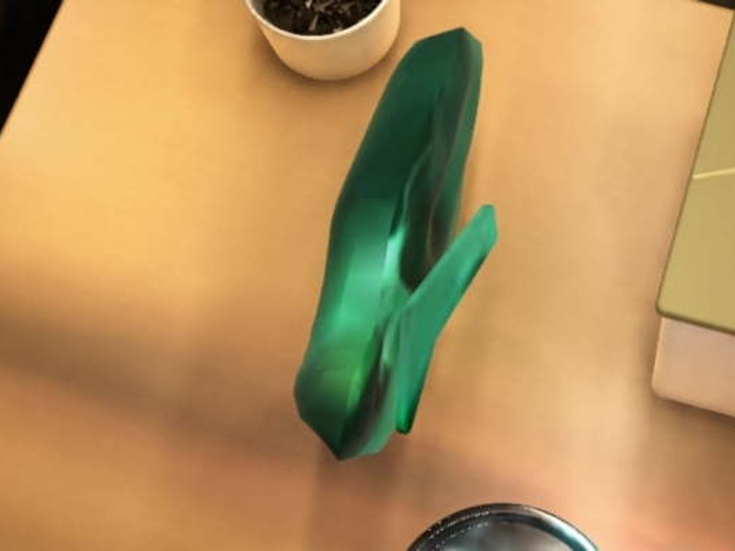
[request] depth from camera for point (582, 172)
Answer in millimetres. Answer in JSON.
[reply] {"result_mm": 670}
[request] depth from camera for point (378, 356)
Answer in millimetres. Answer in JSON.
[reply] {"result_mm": 514}
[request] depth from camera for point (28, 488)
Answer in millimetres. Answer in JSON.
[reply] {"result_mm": 654}
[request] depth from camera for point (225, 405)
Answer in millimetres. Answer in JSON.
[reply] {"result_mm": 655}
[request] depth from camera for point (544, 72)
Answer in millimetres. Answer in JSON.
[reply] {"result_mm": 689}
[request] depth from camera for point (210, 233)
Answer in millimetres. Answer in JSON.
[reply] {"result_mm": 683}
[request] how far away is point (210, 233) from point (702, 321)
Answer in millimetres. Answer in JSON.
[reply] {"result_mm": 282}
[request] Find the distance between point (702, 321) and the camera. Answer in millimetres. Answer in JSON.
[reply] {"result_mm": 484}
